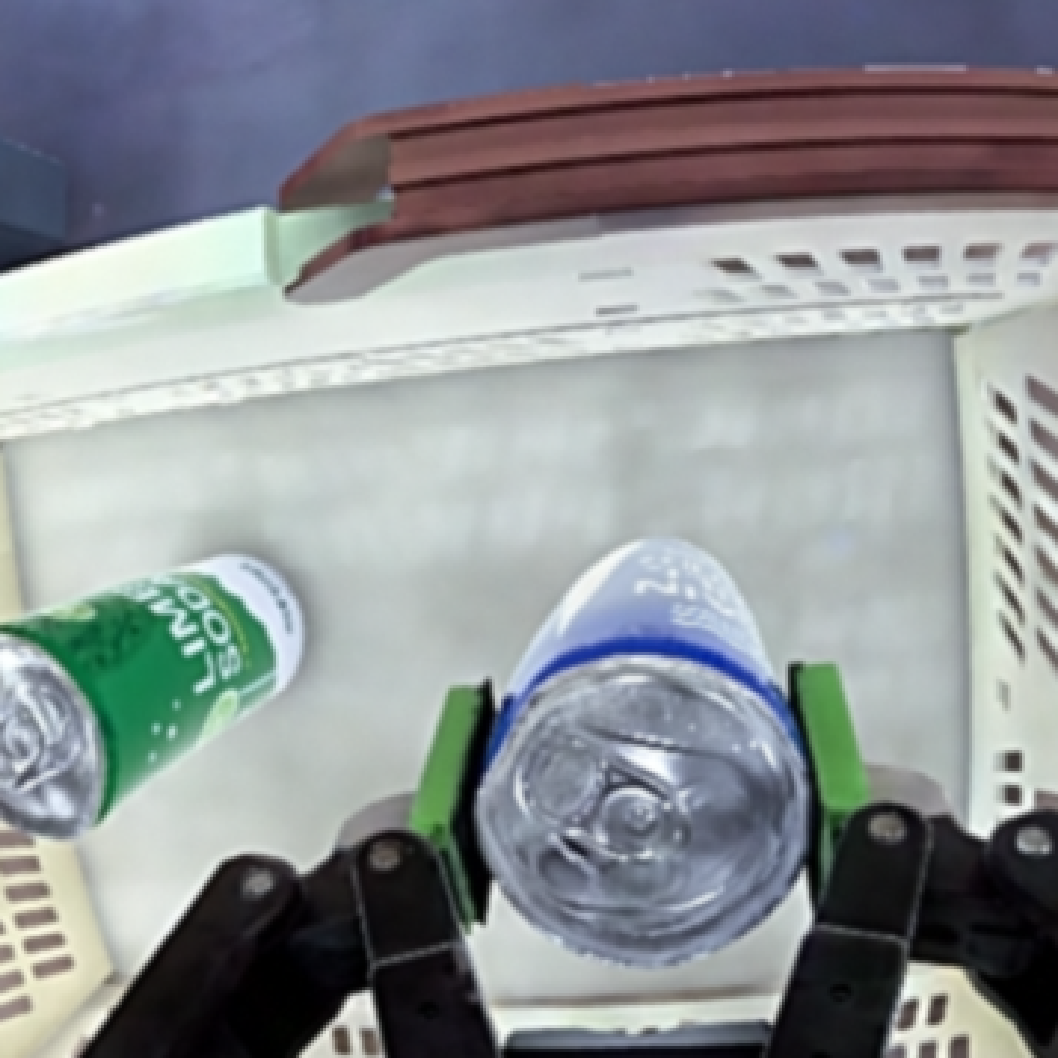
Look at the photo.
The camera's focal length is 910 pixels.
gripper opening for the blue can at column 606, row 840: 5.0cm.
front-most of the cream basket at column 351, row 419, the blue can at column 606, row 840: The blue can.
the green can at column 66, row 730 depth from viewpoint: 17.4cm.
